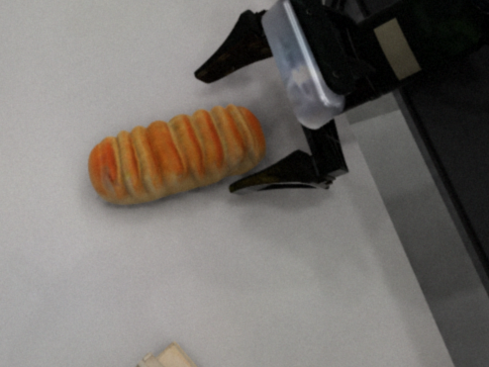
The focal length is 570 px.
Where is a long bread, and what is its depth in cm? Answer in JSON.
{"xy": [192, 138], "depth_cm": 47.4}
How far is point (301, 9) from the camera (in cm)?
36.0
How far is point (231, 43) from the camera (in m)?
0.469
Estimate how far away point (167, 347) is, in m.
0.460
